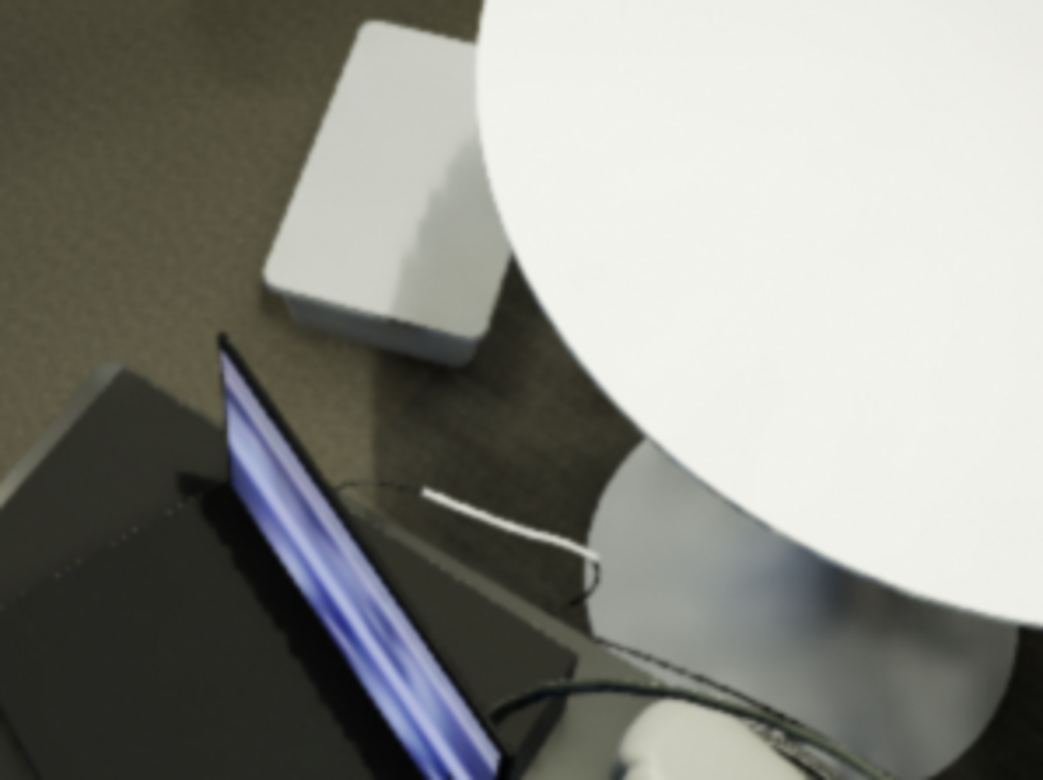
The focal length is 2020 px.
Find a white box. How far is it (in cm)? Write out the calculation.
Location: (404, 197)
Edge pixels: (363, 342), (454, 39)
Size in pixels = sqrt((454 - 363)**2 + (342 - 39)**2) = 316 px
True size ~ 45.2 cm
Depth = focal length * true size / size in pixels = 2020 * 45.2 / 316 = 288.9 cm
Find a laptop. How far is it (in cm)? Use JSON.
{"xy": [288, 718], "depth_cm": 146.6}
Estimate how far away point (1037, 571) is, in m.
1.416
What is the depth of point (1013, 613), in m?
1.398
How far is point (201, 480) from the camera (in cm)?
159.3
